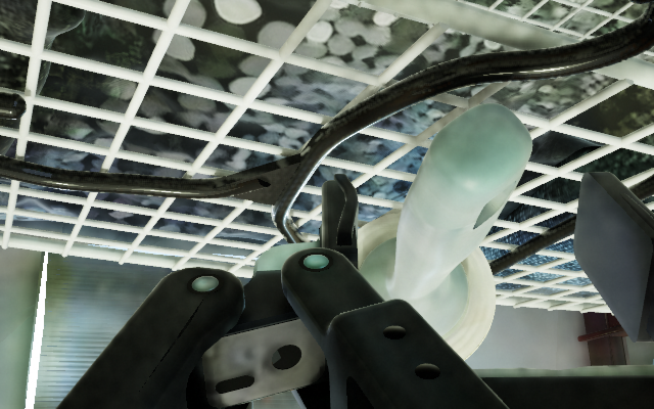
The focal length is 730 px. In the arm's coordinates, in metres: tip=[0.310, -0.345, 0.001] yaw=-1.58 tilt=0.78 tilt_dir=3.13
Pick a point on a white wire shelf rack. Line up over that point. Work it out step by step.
White wire shelf rack: at (590, 32)
Going straight down, the gripper lands at: (455, 153)
Offset right in the image: about 0.151 m
Offset up in the image: about -0.270 m (measured parallel to the ground, though from here the point appears above the landing spot)
Image right, in the arm's axes = (cos(yaw), sin(yaw)) = (cos(-1.58), sin(-1.58)) = (-0.009, -1.000)
Image up, in the arm's axes = (-sin(yaw), cos(yaw)) = (1.000, -0.009)
Move = offset right * image right + offset up * image up = 0.151 * (-0.009, -1.000) + (-0.270) * (1.000, -0.009) = (-0.271, -0.149) m
New position = tip + move = (0.310, -0.345) + (-0.271, -0.149) = (0.039, -0.494) m
Length of the move = sqrt((-0.271)^2 + (-0.149)^2) = 0.309 m
Lined up to begin with (within 0.02 m)? 0.309 >= 0.02, so no
